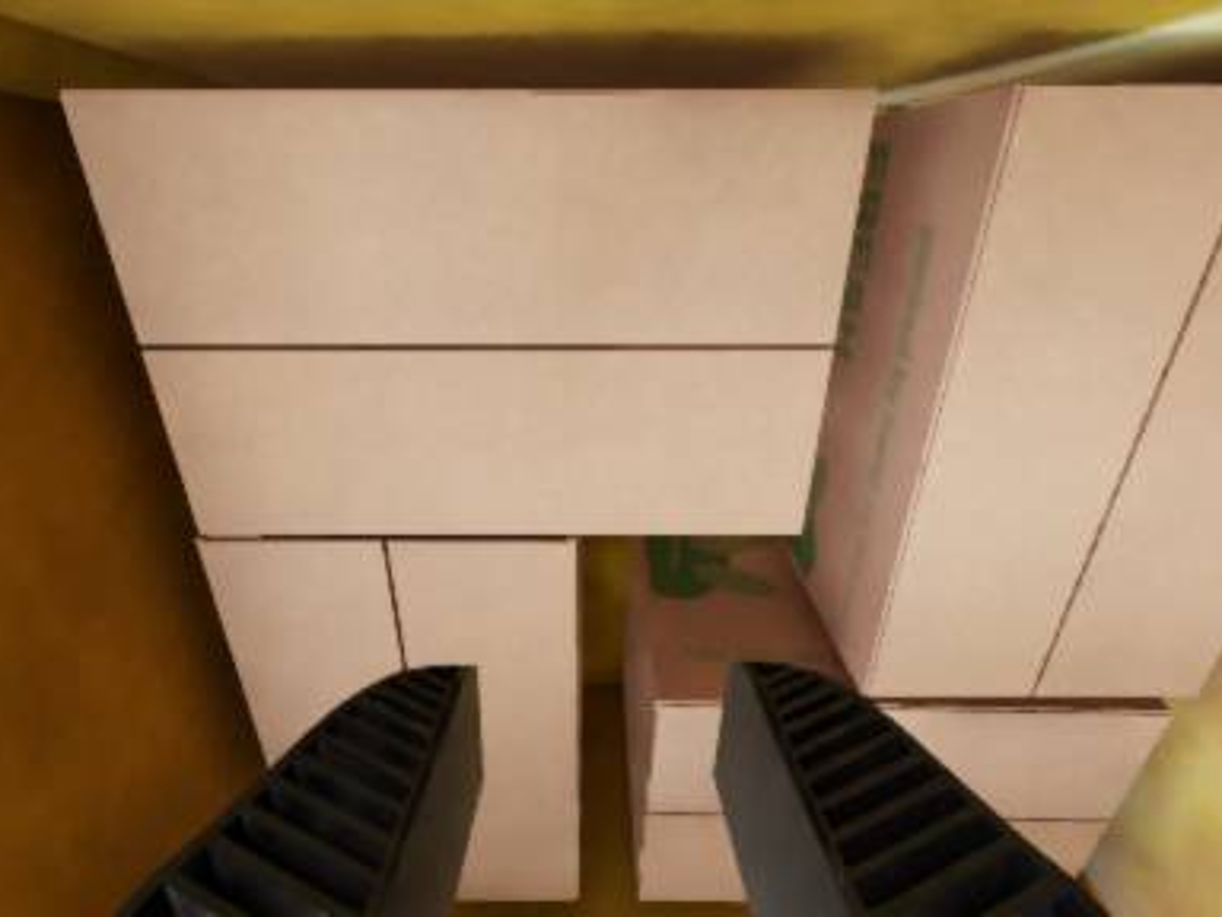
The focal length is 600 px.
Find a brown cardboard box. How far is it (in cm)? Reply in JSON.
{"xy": [679, 237], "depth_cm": 14.1}
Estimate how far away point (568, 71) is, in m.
0.174
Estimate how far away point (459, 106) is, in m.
0.130
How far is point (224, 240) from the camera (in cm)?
14.1
